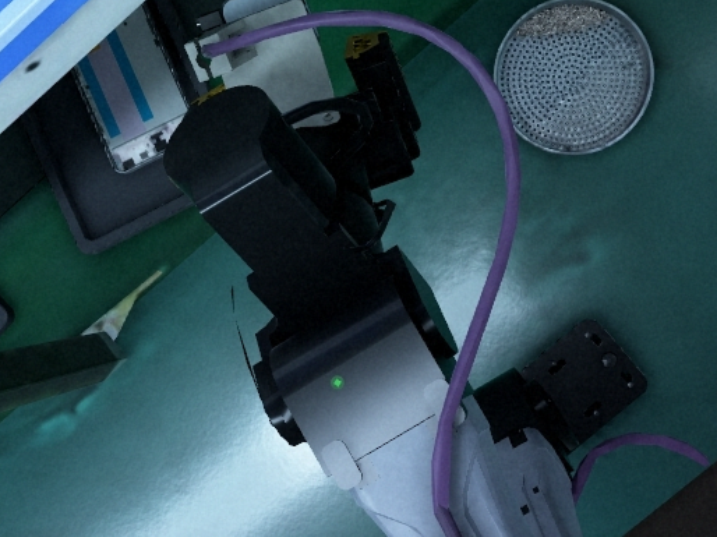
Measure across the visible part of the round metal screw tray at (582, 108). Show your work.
Real size ~ 11.8 cm
Edges: (545, 1), (606, 147)
Size in the image = sqrt((606 - 545)**2 + (147 - 1)**2) = 158 px
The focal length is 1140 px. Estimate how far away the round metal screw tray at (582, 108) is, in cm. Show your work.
Distance from the camera = focal length * real size / size in the image = 1140 * 11.8 / 158 = 85.1 cm
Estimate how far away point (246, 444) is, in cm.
90.0
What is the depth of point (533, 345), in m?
0.867
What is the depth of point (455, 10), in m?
0.874
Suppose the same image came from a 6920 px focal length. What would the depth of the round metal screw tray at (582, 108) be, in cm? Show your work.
Distance from the camera = focal length * real size / size in the image = 6920 * 11.8 / 158 = 516.8 cm
